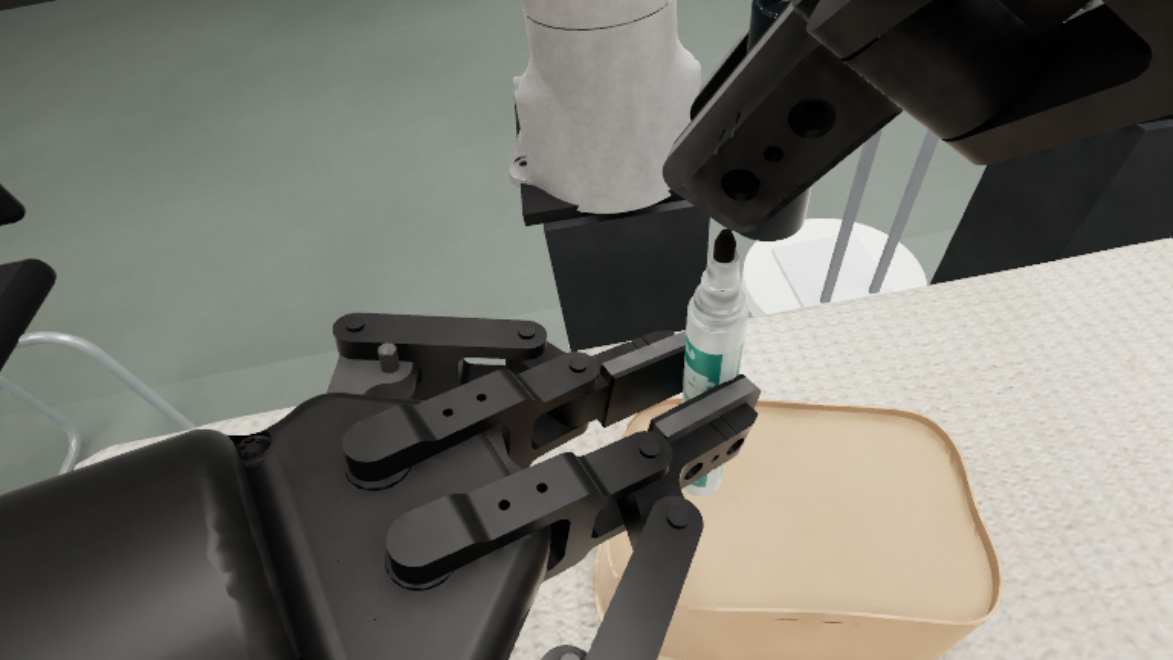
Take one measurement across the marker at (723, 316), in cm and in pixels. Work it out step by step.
Physical size ≈ 1.5 cm
Opposite edges: (687, 315), (748, 318)
Apparent size = √((748 - 687)² + (318 - 315)²) = 61 px
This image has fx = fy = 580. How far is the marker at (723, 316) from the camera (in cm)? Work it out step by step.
Depth = focal length × physical size / apparent size = 580 × 1.5 / 61 = 14.3 cm
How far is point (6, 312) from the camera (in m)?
0.824
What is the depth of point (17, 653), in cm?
7.8
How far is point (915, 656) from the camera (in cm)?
23.4
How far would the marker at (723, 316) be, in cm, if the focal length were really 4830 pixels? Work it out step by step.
Depth = focal length × physical size / apparent size = 4830 × 1.5 / 61 = 118.8 cm
